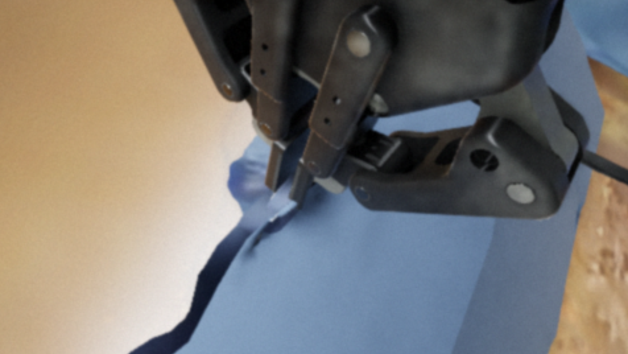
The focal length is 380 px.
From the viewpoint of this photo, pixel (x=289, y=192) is 6 in away.
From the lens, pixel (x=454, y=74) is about 3 in away.
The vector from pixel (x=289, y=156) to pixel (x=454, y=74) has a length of 3 in.
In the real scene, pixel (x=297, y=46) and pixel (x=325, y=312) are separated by 5 in, point to point.
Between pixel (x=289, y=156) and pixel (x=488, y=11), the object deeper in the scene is pixel (x=289, y=156).
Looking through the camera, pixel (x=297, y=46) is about 4 in away.
